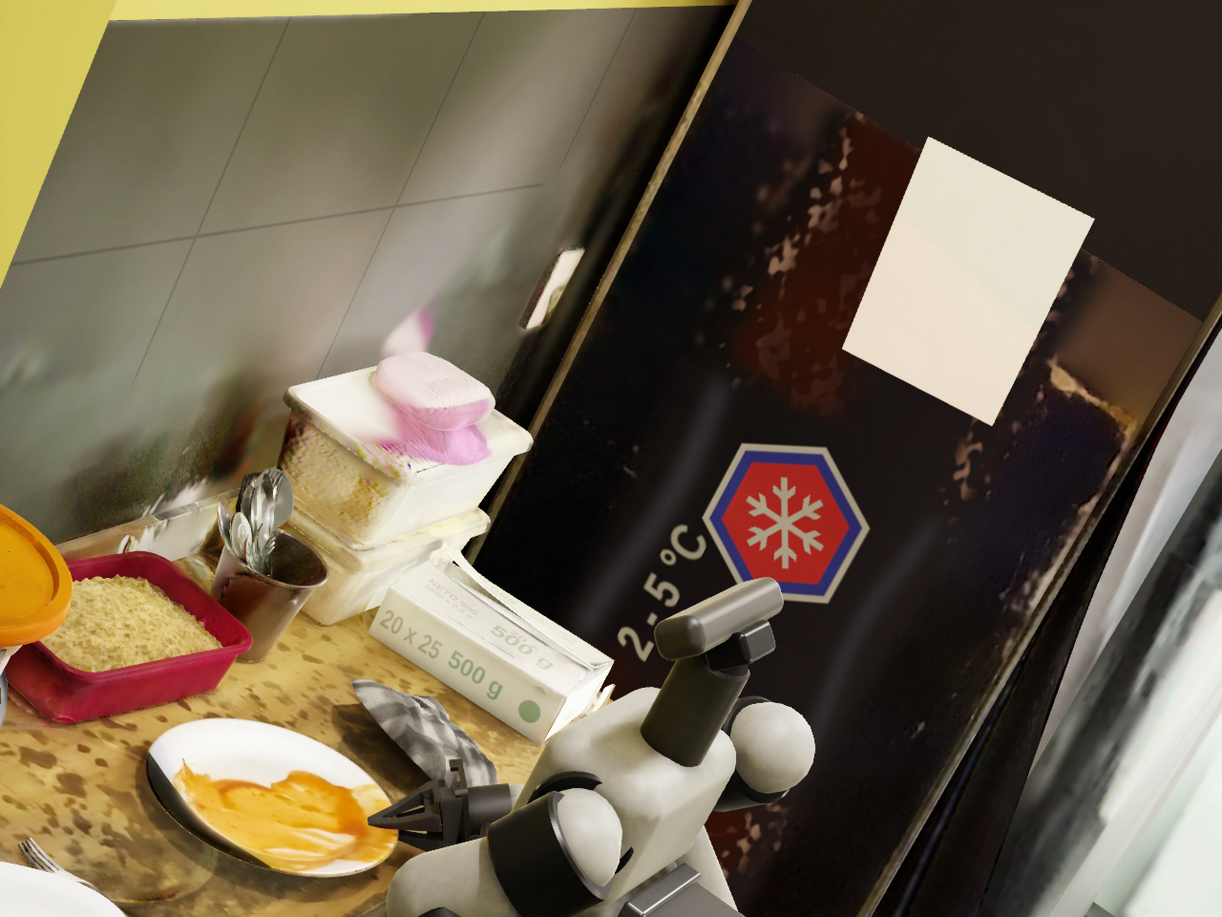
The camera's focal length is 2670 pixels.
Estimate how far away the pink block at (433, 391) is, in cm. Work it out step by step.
Real size: about 13.9 cm
Opposite edges: (383, 359), (480, 421)
Apparent size = sqrt((480 - 383)^2 + (421 - 359)^2) = 115 px
Depth = focal length * real size / apparent size = 2670 * 13.9 / 115 = 322.7 cm
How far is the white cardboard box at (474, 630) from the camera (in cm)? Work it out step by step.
Real size: about 27.9 cm
Opposite edges: (397, 580), (589, 706)
Apparent size = sqrt((589 - 397)^2 + (706 - 580)^2) = 230 px
Depth = focal length * real size / apparent size = 2670 * 27.9 / 230 = 323.9 cm
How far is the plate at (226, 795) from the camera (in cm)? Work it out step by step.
Real size: about 26.7 cm
Opposite edges: (146, 755), (397, 839)
Apparent size = sqrt((397 - 146)^2 + (839 - 755)^2) = 265 px
Depth = focal length * real size / apparent size = 2670 * 26.7 / 265 = 269.0 cm
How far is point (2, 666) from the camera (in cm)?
231.6
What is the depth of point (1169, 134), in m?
3.285
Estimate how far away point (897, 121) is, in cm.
343.7
